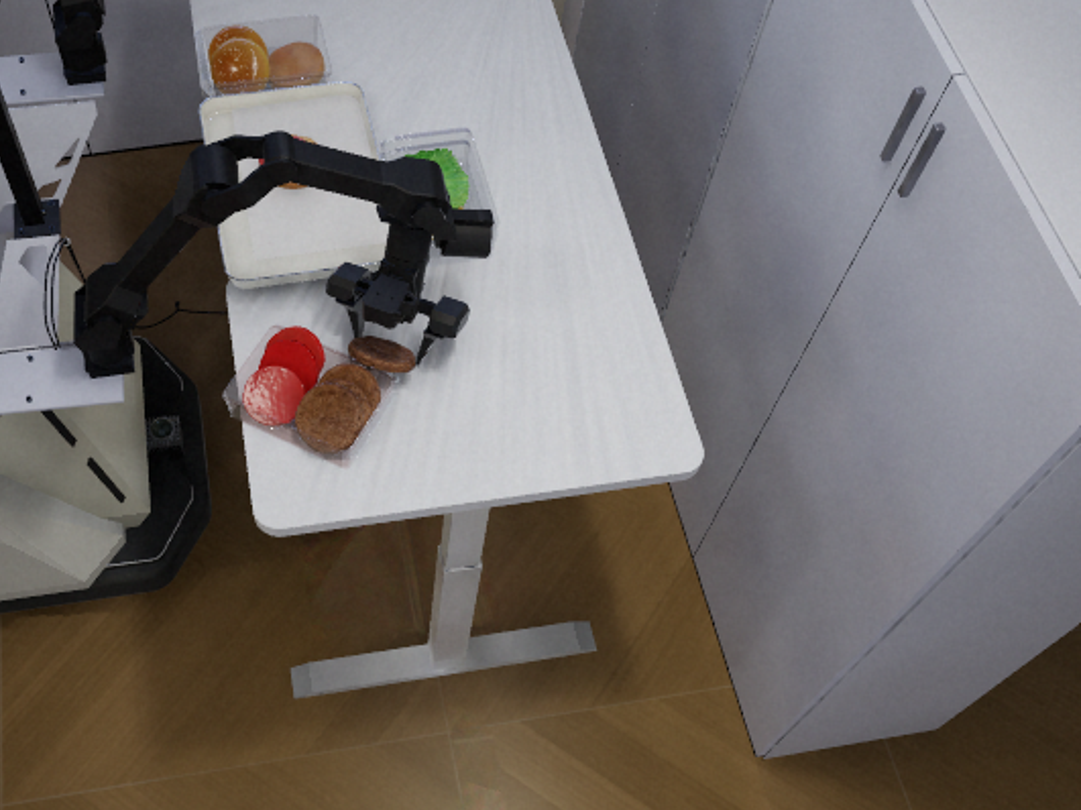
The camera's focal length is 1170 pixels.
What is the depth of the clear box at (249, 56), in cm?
184.1
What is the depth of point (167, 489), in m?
2.296
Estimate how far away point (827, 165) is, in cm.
162.5
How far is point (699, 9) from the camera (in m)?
1.984
